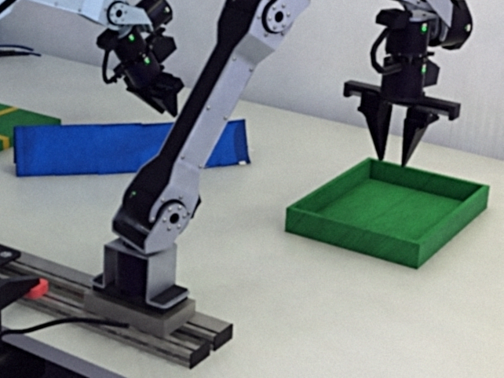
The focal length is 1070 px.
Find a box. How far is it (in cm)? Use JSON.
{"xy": [385, 199], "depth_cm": 172.1}
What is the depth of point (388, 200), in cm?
171.8
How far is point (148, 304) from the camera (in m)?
1.252
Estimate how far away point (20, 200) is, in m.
1.675
